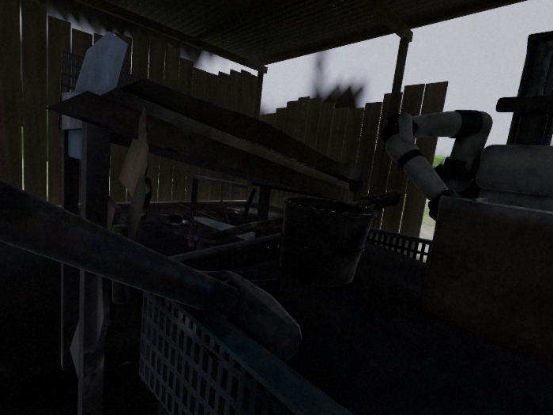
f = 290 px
Please report the distance between the lens and the spot at column 122, row 291. (in m) Round it.
0.51 m

What distance is the spot at column 410, row 176 from the camera at? (in m) Round it.
0.85 m

How far are the metal bucket at column 326, row 225 and the sledgehammer at column 12, row 222 from each other? (in m) Round it.
0.50 m

How far off is the spot at column 389, row 149 from the spot at column 122, row 291? (in m) Round it.
0.79 m

For this image, determine the depth of the sledgehammer at column 12, row 222. (in m) Round it.
0.22 m

